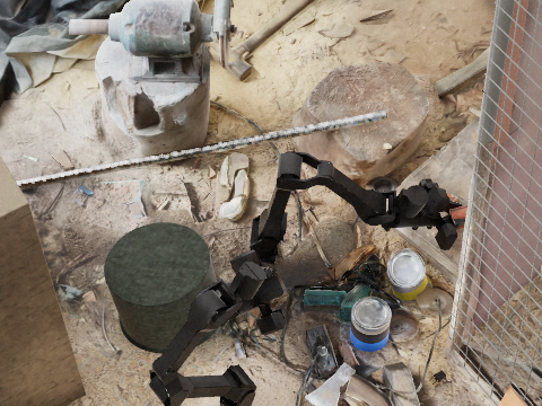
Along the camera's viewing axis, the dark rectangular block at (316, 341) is 4.18 meters out.
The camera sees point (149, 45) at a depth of 4.20 meters.
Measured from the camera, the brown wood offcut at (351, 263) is 4.33 meters away.
